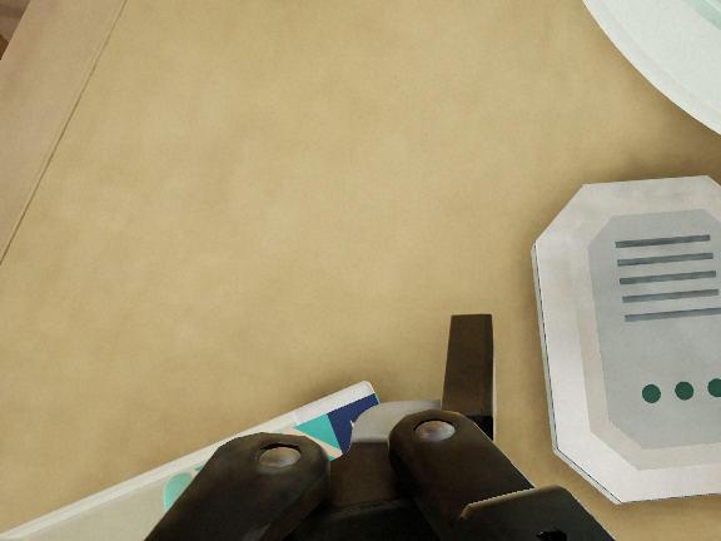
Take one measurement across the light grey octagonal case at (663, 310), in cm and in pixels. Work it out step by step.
True size ≈ 5.9 cm
Endpoints: (649, 179), (684, 497)
Apparent size = √((684 - 649)² + (497 - 179)²) = 320 px
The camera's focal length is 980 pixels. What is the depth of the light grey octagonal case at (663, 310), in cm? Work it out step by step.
Depth = focal length · true size / apparent size = 980 · 5.9 / 320 = 18.1 cm
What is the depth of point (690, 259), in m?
0.182
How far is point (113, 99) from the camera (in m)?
0.208
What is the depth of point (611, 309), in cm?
18.0
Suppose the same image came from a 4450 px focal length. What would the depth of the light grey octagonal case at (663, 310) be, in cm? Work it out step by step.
Depth = focal length · true size / apparent size = 4450 · 5.9 / 320 = 82.0 cm
